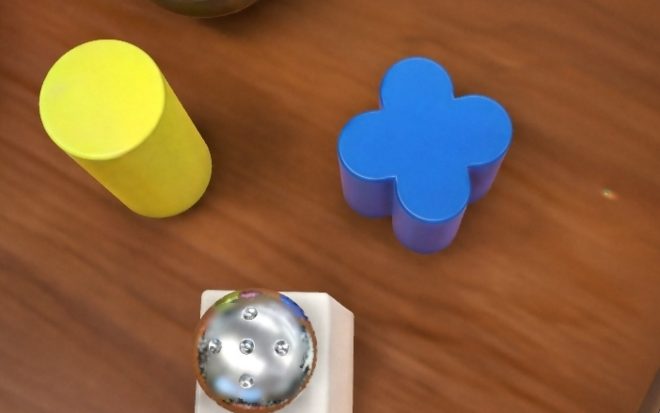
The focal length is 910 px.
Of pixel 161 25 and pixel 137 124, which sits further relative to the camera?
pixel 161 25

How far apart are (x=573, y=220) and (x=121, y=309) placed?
13.1 cm

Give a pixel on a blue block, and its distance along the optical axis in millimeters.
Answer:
(391, 157), 225 millimeters

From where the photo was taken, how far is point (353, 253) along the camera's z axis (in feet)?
0.85

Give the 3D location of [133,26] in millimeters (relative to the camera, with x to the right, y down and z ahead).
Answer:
(-61, -55, 282)

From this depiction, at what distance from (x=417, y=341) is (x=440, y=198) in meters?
0.05

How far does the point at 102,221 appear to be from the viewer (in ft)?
0.88

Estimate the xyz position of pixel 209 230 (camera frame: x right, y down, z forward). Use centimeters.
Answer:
(-3.5, 0.7, 26.4)

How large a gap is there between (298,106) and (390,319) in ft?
0.23

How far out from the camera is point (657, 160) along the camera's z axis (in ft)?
0.86

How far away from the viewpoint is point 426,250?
0.25 meters

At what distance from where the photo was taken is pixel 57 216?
0.27 metres

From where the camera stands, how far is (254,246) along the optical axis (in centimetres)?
26.2

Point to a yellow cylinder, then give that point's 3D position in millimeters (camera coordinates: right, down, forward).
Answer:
(132, 155), at (-46, -12, 212)

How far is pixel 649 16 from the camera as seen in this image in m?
0.27

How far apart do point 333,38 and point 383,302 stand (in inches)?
3.23

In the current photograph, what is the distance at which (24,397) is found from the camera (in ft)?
0.84

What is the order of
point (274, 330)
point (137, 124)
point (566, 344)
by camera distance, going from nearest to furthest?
1. point (274, 330)
2. point (137, 124)
3. point (566, 344)

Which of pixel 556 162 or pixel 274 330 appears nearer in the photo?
pixel 274 330
